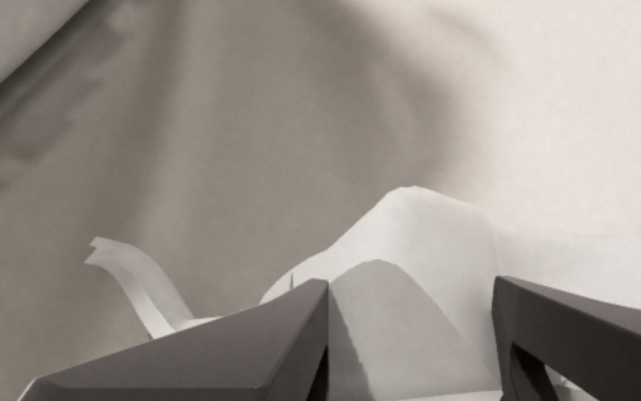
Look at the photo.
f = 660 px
Comparing how far the spot at pixel (315, 294) and the spot at pixel (77, 222) are from the camera, the nearer is the spot at pixel (315, 294).
The picture puts the spot at pixel (226, 55) at a depth of 27 cm.
The spot at pixel (34, 315) lies at roughly 22 cm from the camera.
The spot at pixel (134, 185) lies at roughly 24 cm from the camera.
The distance from the camera to the spot at pixel (417, 81) is 26 cm.
In camera coordinates, the spot at pixel (76, 185) has a depth of 24 cm.
